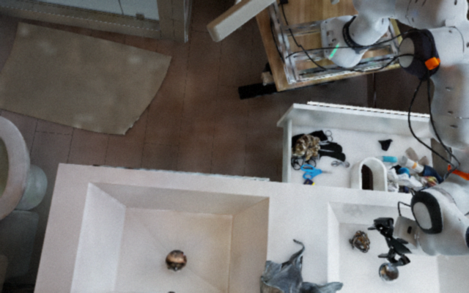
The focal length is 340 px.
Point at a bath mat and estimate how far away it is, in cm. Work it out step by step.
Position in the image: (50, 60)
Endpoints: (5, 63), (153, 98)
Apparent size = √((153 - 5)² + (98 - 63)²) = 152 px
Actual size ≈ 85.4 cm
Depth = focal length · actual size / apparent size = 340 · 85.4 / 152 = 191.0 cm
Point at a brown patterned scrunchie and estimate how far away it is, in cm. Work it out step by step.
Position in the image: (310, 141)
Endpoints: (295, 143), (318, 150)
Apparent size = √((318 - 295)² + (150 - 143)²) = 24 px
Actual size ≈ 10.1 cm
Depth = focal length · actual size / apparent size = 340 · 10.1 / 24 = 143.1 cm
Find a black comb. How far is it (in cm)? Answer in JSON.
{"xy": [335, 149], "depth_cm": 142.1}
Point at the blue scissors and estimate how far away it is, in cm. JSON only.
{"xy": [318, 172], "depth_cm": 138.3}
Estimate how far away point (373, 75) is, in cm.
216.4
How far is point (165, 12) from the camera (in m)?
1.82
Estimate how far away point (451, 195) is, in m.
0.86
